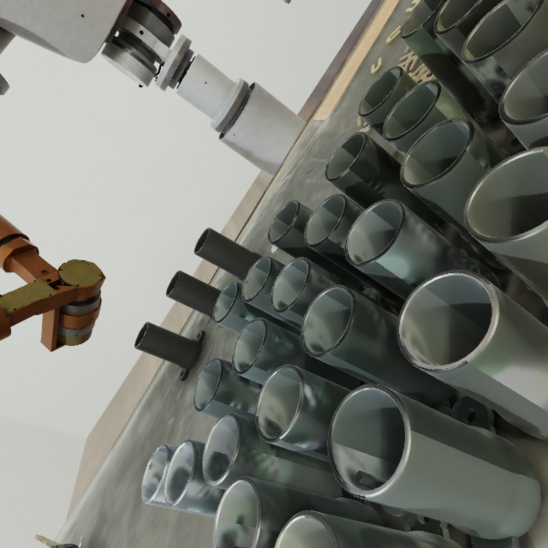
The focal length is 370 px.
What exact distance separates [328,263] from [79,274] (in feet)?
1.604

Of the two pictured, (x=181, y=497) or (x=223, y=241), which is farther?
(x=223, y=241)

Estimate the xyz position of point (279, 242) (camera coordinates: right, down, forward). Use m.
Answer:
(0.002, -0.013, 0.153)

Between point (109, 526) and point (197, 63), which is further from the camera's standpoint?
point (197, 63)

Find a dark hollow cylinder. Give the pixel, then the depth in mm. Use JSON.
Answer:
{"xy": [169, 345], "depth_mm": 277}

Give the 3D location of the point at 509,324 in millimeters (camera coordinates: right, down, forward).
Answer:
(41, 9, 65)

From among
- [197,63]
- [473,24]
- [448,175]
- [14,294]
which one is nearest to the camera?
[448,175]

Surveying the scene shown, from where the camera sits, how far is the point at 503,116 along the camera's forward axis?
0.083m

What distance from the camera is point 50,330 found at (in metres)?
0.561

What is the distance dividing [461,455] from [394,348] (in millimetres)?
31

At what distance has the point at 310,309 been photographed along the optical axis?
110 mm

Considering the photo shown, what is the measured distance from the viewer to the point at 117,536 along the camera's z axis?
0.258 meters

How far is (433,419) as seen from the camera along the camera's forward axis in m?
0.074

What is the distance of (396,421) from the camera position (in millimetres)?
89

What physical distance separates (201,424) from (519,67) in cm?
22.9

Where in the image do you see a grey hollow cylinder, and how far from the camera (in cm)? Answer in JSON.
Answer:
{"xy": [480, 330], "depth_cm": 8.9}

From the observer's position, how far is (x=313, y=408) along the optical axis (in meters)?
0.096

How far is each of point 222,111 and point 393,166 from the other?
0.812 meters

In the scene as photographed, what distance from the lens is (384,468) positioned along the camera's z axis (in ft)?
0.283
